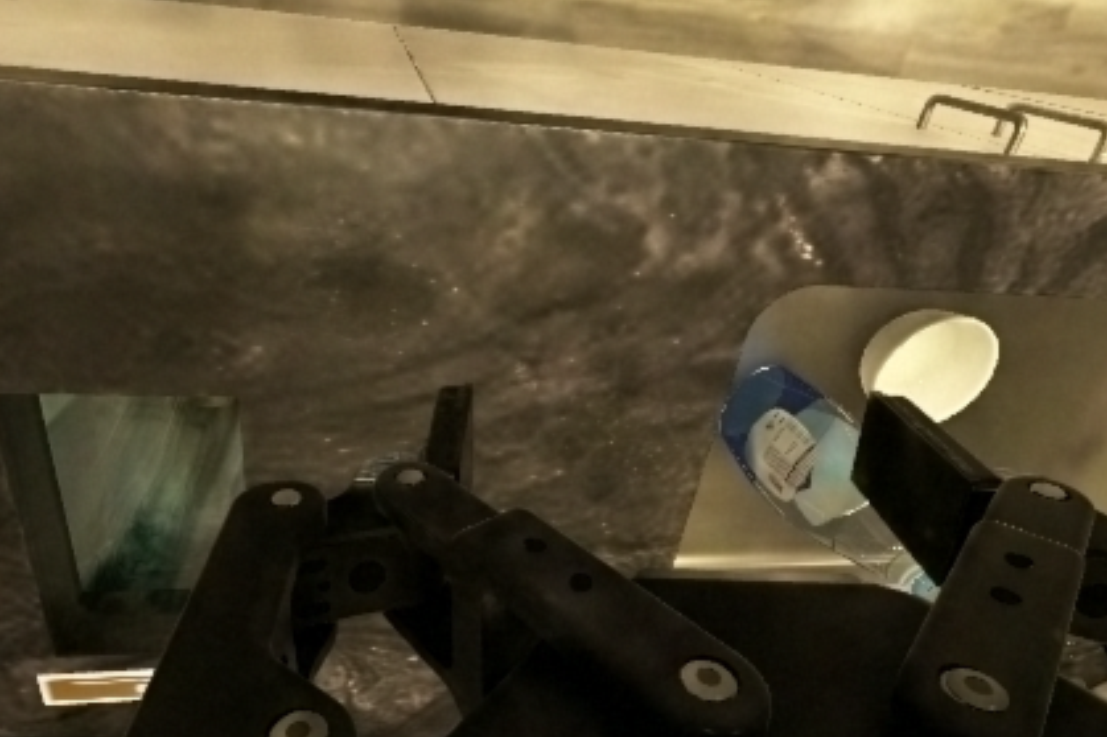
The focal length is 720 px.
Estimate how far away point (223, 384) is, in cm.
44.6
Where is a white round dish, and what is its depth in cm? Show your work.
Location: (910, 360)
Endpoints: (871, 340), (987, 381)
Size in pixels = sqrt((987 - 871)**2 + (381 - 340)**2) = 123 px
True size ~ 11.6 cm
Distance from the camera = focal length * true size / size in pixels = 720 * 11.6 / 123 = 67.9 cm
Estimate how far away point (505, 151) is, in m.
0.400
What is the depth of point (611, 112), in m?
0.522
